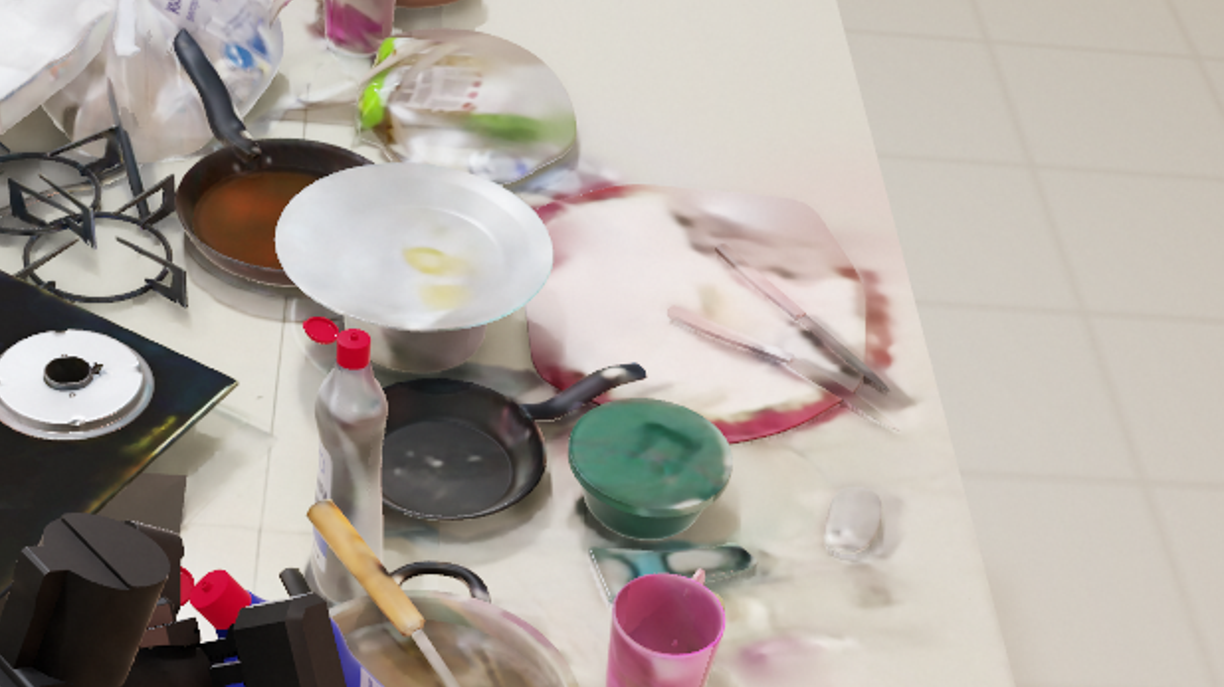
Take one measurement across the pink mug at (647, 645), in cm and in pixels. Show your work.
Real size ≈ 8.2 cm
Edge pixels: (608, 642), (716, 652)
Size in pixels = √((716 − 608)² + (652 − 642)²) = 108 px
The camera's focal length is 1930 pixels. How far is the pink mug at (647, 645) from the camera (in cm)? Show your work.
Depth = focal length × real size ÷ size in pixels = 1930 × 8.2 ÷ 108 = 146.5 cm
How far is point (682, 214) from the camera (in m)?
1.948
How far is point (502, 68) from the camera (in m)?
2.037
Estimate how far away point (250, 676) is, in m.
0.938
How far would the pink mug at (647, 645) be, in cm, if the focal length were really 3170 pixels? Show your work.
Depth = focal length × real size ÷ size in pixels = 3170 × 8.2 ÷ 108 = 240.7 cm
